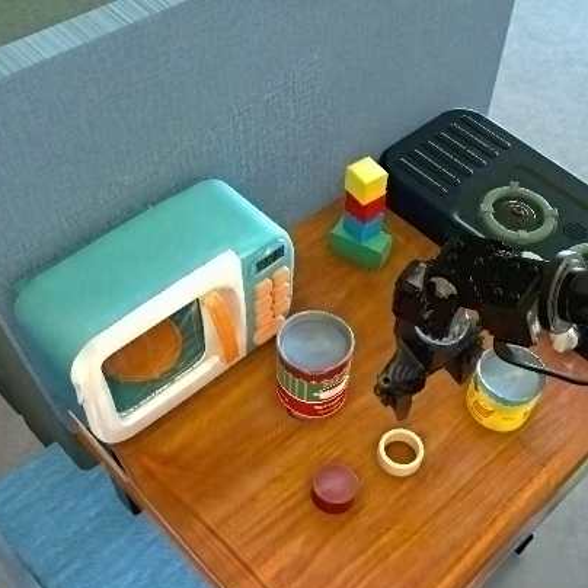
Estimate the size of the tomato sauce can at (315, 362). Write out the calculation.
True size ≈ 10.1 cm
Edges: (315, 311), (315, 417)
Apparent size = 417 - 311 = 106 px
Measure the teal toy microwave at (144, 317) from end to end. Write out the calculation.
True size ≈ 23.8 cm
Edges: (43, 377), (286, 234)
Apparent size = √((286 - 43)² + (377 - 234)²) = 282 px
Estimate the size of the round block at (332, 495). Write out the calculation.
True size ≈ 4.5 cm
Edges: (328, 513), (340, 464)
Apparent size = √((340 - 328)² + (513 - 464)²) = 50 px
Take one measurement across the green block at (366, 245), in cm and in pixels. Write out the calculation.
True size ≈ 6.7 cm
Edges: (331, 231), (388, 255)
Apparent size = √((388 - 331)² + (255 - 231)²) = 62 px
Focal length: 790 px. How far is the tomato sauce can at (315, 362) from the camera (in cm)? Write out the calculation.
Depth = focal length × true size / apparent size = 790 × 10.1 / 106 = 75.3 cm
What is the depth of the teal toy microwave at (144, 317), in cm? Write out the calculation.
Depth = focal length × true size / apparent size = 790 × 23.8 / 282 = 66.7 cm
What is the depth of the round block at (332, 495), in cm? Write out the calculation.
Depth = focal length × true size / apparent size = 790 × 4.5 / 50 = 71.1 cm
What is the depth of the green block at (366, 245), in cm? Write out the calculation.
Depth = focal length × true size / apparent size = 790 × 6.7 / 62 = 85.4 cm
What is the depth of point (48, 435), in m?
1.012
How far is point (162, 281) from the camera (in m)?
0.626
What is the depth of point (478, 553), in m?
0.682
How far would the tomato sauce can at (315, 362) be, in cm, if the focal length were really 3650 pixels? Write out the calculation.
Depth = focal length × true size / apparent size = 3650 × 10.1 / 106 = 347.8 cm
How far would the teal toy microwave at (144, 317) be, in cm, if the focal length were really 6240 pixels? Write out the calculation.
Depth = focal length × true size / apparent size = 6240 × 23.8 / 282 = 526.6 cm
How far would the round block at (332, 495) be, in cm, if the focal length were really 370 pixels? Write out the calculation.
Depth = focal length × true size / apparent size = 370 × 4.5 / 50 = 33.3 cm
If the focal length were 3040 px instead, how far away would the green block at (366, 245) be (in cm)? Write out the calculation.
Depth = focal length × true size / apparent size = 3040 × 6.7 / 62 = 328.5 cm
